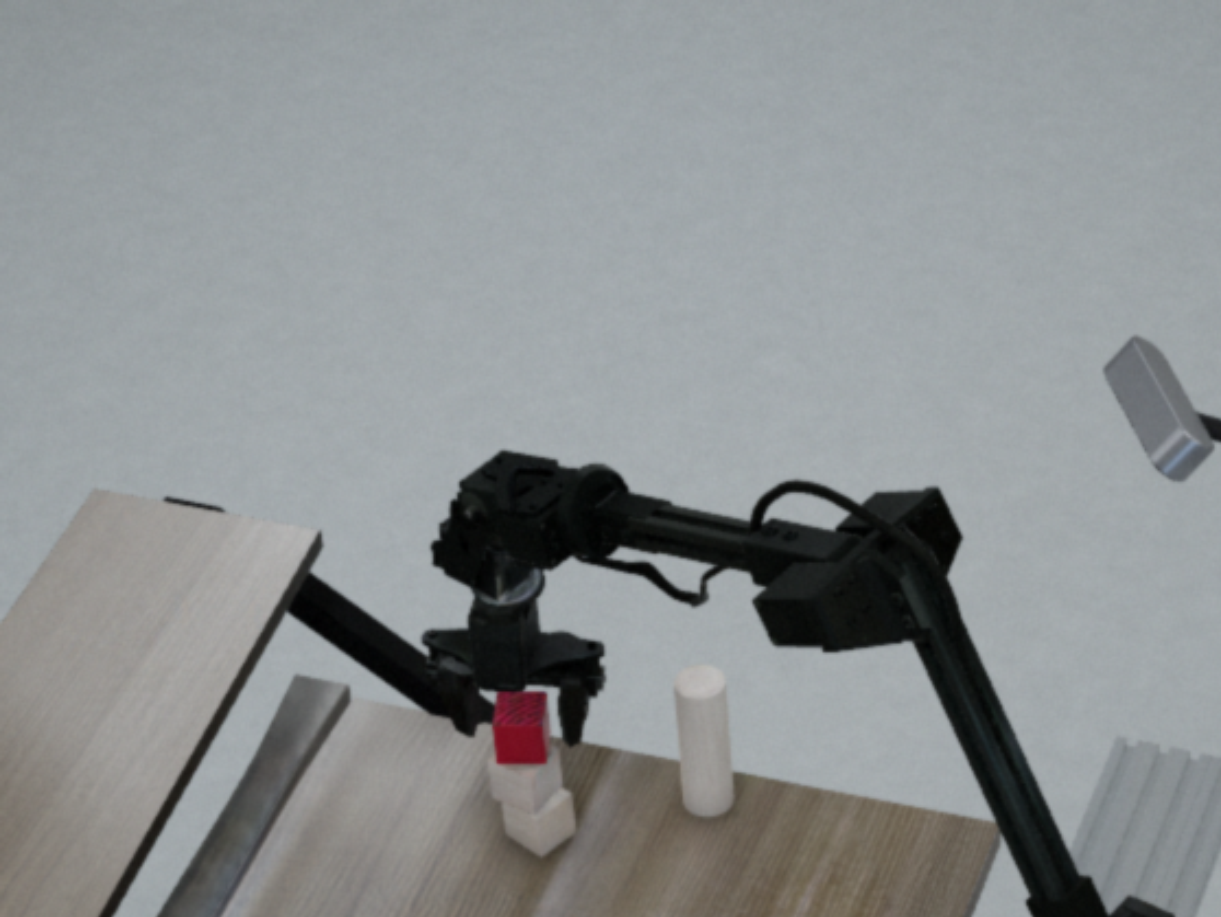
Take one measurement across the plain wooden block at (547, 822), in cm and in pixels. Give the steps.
Physical span ≈ 4.1 cm
Edge pixels: (507, 834), (575, 814)
Apparent span = √((575 - 507)² + (834 - 814)²) = 71 px
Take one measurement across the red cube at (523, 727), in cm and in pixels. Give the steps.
Physical span ≈ 3.2 cm
Edge pixels: (492, 727), (549, 727)
Apparent span = 549 - 492 = 57 px
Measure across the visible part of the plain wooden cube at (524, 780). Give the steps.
Physical span ≈ 4.1 cm
Edge pixels: (490, 784), (562, 776)
Apparent span = √((562 - 490)² + (784 - 776)²) = 72 px
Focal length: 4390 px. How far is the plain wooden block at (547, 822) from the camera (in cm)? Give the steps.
Depth = focal length · physical span / apparent span = 4390 · 4.1 / 71 = 253.5 cm
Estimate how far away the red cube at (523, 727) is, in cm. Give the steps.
Depth = focal length · physical span / apparent span = 4390 · 3.2 / 57 = 246.5 cm
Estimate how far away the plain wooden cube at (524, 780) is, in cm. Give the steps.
Depth = focal length · physical span / apparent span = 4390 · 4.1 / 72 = 250.0 cm
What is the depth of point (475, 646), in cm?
240.2
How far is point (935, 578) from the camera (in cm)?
216.1
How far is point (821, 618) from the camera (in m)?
2.155
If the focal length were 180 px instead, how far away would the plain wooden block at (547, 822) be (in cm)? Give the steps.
Depth = focal length · physical span / apparent span = 180 · 4.1 / 71 = 10.4 cm
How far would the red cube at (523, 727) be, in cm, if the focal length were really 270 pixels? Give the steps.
Depth = focal length · physical span / apparent span = 270 · 3.2 / 57 = 15.2 cm
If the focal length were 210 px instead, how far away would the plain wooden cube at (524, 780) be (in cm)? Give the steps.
Depth = focal length · physical span / apparent span = 210 · 4.1 / 72 = 12.0 cm
